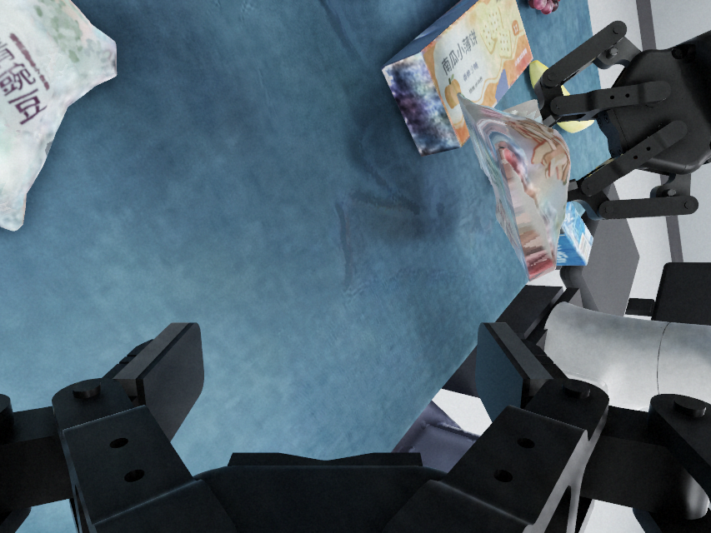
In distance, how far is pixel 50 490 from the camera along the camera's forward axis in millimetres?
91

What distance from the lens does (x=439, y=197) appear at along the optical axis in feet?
1.709

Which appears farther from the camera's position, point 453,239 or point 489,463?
point 453,239

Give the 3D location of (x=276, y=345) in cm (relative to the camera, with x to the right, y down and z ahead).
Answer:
(-6.2, 6.2, 37.7)

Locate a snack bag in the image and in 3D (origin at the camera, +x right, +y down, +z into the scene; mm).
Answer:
(523, 175), at (84, -46, 240)

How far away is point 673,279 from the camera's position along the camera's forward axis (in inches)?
68.30

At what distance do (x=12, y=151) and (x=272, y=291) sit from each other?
0.623 feet

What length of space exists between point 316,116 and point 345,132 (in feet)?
0.112

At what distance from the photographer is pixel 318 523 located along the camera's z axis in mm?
63

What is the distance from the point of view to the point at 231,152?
34.6 centimetres

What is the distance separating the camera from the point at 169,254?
317mm

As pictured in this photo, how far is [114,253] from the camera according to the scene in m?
0.293

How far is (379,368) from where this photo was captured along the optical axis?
45.9 cm

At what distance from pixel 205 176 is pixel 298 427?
213 millimetres

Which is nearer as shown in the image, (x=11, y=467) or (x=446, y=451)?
(x=11, y=467)

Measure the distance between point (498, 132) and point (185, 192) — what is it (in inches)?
8.05

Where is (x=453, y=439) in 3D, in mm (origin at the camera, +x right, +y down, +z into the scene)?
(142, 251, 694)

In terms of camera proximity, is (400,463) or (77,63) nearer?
(400,463)
